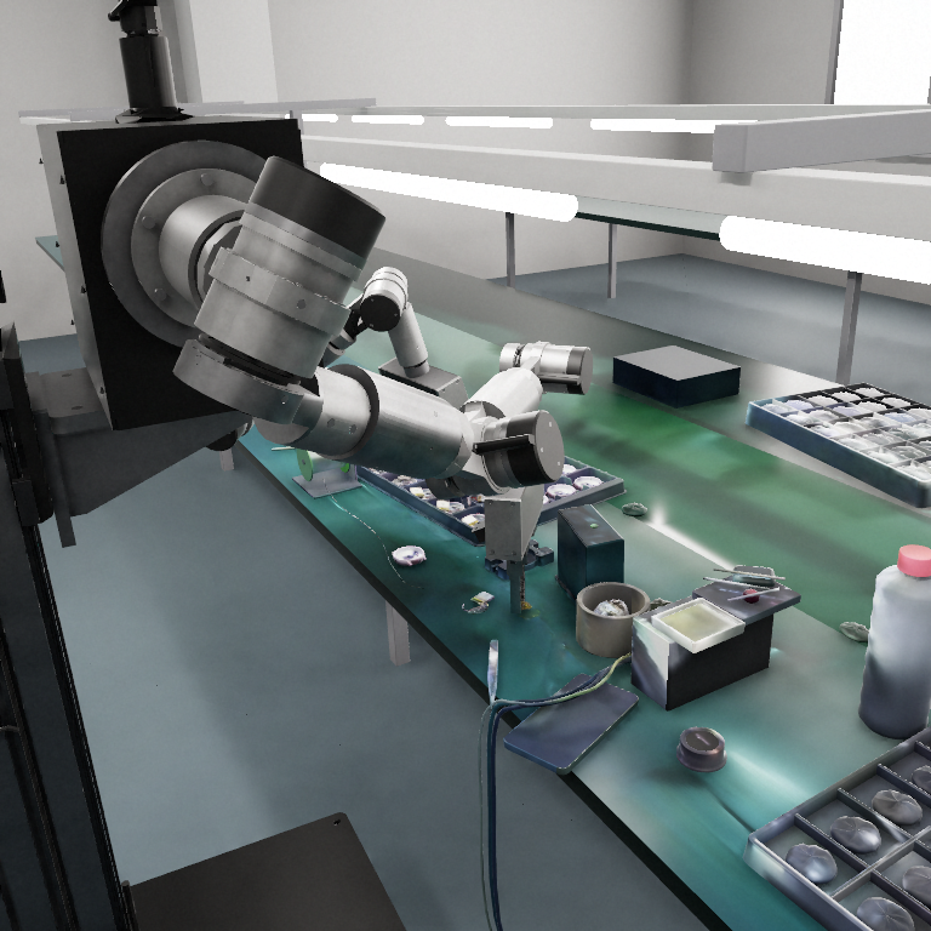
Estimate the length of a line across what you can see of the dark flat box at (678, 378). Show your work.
Physical size ≈ 26.8 cm
Opposite edges: (613, 357), (731, 395)
Size in the image = sqrt((731 - 613)^2 + (395 - 357)^2) = 124 px
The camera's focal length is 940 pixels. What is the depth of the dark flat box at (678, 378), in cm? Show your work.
Distance = focal length * physical size / size in the image = 940 * 26.8 / 124 = 203.2 cm
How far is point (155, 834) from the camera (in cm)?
190.8
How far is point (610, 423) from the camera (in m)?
1.865
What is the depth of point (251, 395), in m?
0.524
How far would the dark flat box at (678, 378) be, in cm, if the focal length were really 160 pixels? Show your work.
Distance = focal length * physical size / size in the image = 160 * 26.8 / 124 = 34.6 cm
